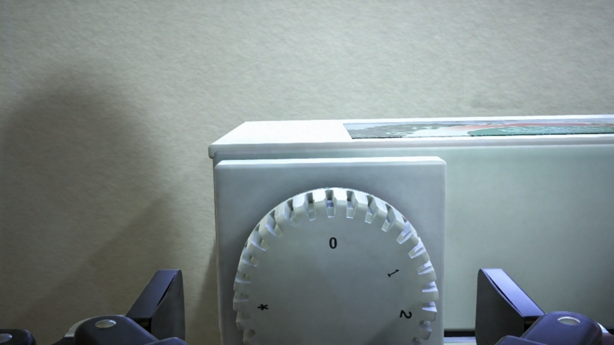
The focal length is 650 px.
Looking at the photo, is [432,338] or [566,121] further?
[566,121]

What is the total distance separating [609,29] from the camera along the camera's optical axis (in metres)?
0.34

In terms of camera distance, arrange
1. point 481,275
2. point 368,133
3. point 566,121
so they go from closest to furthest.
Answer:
point 481,275 < point 368,133 < point 566,121

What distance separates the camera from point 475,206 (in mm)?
228

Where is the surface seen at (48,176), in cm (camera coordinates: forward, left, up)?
(35.2, 13.9, -0.2)

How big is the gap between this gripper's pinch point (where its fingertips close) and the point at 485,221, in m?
0.07

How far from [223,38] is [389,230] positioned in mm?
191

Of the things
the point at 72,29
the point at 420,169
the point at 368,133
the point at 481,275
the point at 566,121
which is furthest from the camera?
the point at 72,29

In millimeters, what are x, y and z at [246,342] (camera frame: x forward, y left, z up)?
(189, 18, -49)

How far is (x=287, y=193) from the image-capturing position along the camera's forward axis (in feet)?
0.71

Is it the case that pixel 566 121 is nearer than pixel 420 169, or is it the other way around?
pixel 420 169

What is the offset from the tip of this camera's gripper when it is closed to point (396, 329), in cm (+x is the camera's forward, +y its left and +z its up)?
(0.1, -2.0, -1.2)

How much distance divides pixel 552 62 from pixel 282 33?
0.14 metres

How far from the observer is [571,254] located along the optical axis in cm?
23.0

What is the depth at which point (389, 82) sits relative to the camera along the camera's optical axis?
34.3cm

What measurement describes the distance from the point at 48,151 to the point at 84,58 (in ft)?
0.18

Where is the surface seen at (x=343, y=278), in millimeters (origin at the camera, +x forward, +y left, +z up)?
(185, -10, -30)

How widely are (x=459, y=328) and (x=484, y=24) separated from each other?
0.566ft

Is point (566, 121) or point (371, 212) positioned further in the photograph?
point (566, 121)

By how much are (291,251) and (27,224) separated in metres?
0.23

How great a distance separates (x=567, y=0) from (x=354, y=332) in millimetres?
234

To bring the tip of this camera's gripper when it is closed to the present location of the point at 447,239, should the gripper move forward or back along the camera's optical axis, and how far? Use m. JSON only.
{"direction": "forward", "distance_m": 0.043}

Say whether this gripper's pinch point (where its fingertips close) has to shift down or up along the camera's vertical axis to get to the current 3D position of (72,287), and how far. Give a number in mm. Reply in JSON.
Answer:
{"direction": "down", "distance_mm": 31}

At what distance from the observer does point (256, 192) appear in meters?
0.21

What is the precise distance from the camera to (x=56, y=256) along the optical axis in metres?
0.36

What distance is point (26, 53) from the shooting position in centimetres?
34.2

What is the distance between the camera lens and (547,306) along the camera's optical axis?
0.23 m
